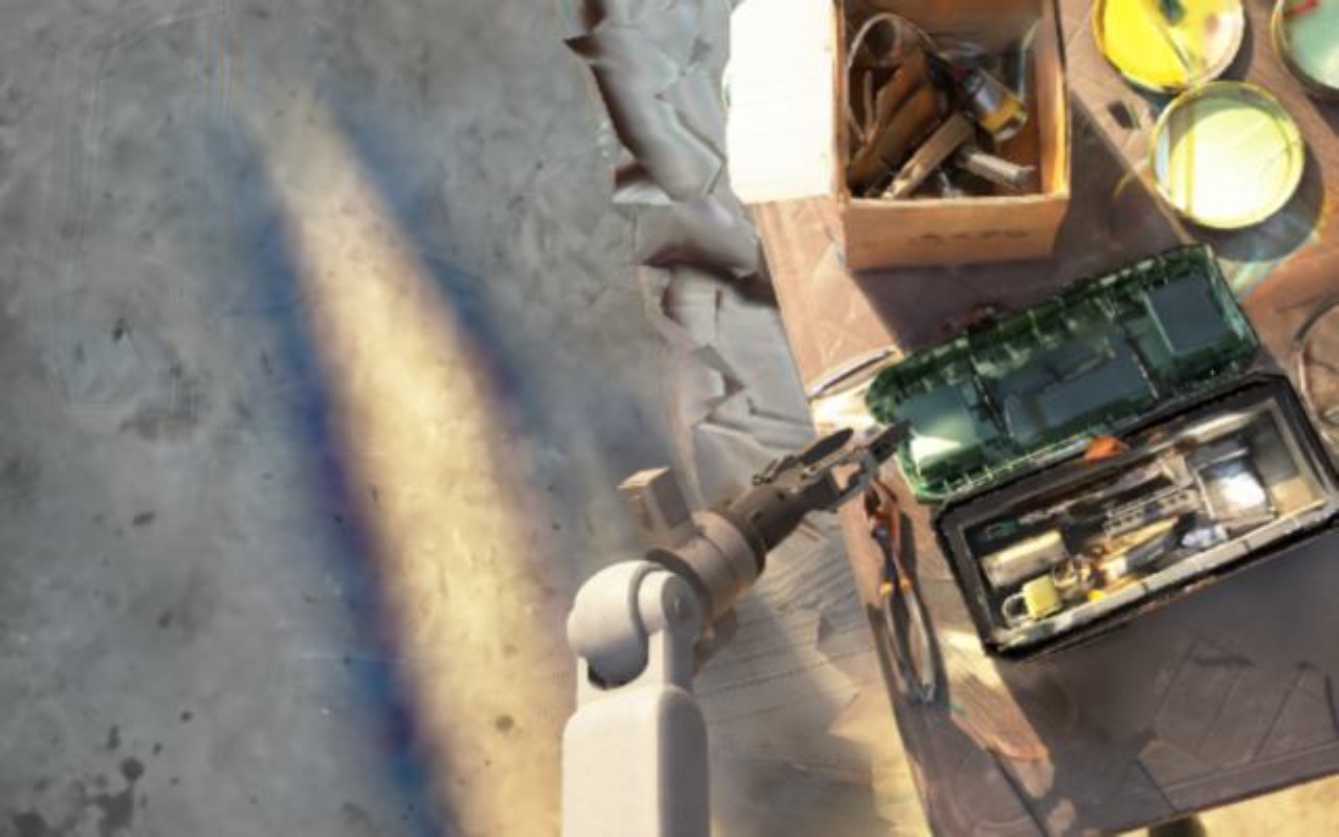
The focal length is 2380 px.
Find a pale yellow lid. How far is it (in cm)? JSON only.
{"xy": [1229, 137], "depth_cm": 209.4}
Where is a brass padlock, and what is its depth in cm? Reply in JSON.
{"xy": [1042, 591], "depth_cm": 195.0}
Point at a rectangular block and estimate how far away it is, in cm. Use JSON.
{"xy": [1055, 549], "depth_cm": 196.1}
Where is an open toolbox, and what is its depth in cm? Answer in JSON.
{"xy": [1168, 348], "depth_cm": 199.4}
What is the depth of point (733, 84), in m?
1.978
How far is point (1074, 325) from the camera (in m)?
2.059
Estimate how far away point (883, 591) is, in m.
2.030
